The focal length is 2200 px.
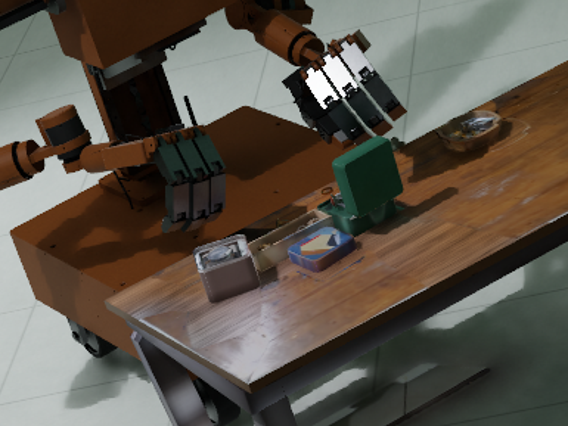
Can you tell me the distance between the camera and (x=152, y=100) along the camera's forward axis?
169.76 inches

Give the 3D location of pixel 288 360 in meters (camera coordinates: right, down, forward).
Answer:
(0.007, 0.225, 3.354)

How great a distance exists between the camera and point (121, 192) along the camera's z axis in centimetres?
432.7

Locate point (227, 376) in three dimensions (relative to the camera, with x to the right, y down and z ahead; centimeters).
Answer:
(-8.6, 25.2, 338.5)

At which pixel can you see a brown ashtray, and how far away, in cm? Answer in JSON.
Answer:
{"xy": [490, 134], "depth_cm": 382.2}

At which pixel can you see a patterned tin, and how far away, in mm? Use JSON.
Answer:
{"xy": [329, 249], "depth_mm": 3596}

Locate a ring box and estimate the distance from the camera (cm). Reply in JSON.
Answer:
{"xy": [276, 251], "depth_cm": 364.9}

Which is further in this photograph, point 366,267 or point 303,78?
point 303,78

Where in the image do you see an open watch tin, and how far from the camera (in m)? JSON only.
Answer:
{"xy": [217, 283], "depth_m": 3.577}

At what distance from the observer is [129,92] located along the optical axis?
4.280m

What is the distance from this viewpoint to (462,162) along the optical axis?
3797mm

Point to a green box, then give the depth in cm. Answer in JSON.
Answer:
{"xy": [376, 177], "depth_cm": 361.1}

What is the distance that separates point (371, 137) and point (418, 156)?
184 millimetres

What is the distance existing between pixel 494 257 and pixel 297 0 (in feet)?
3.162

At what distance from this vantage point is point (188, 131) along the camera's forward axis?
11.939 feet

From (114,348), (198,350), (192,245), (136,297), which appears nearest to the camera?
(198,350)

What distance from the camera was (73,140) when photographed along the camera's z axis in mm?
3833

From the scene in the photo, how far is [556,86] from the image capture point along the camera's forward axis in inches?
156.21

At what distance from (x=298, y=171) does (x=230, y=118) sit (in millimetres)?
378

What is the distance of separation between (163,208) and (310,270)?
0.706 m

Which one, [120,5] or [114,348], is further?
[114,348]

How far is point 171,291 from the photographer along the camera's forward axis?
3681mm
